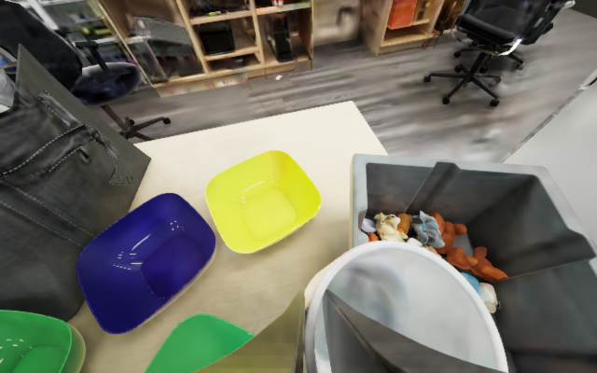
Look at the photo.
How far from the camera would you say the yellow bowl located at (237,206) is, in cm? 48.1 cm.
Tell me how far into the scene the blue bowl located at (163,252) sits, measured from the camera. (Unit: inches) 17.2 in.
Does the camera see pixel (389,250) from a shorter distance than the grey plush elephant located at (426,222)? Yes.
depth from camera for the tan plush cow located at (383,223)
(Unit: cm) 36.4 cm.
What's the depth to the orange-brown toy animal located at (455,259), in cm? 35.3 cm.
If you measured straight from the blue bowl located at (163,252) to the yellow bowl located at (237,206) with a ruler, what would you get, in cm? 17.1 cm.
